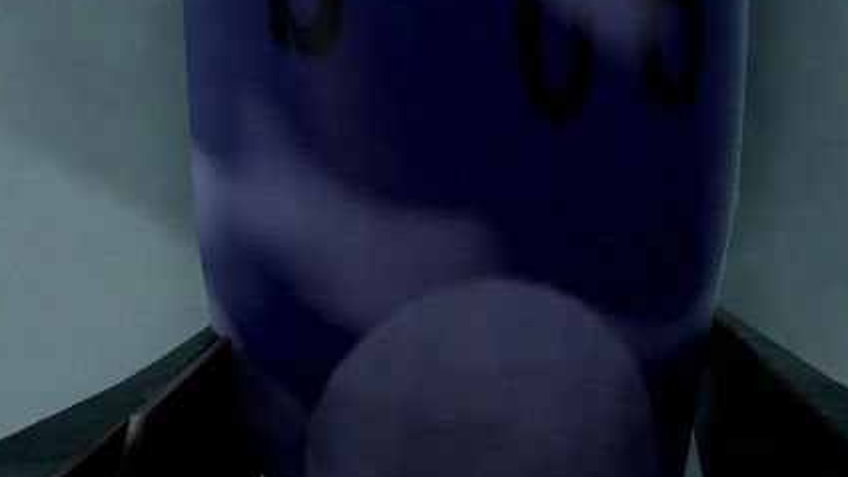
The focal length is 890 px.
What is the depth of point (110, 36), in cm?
13.7
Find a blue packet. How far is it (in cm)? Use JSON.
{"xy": [531, 102], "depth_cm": 9.4}
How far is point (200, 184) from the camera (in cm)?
11.7
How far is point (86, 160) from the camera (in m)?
0.146
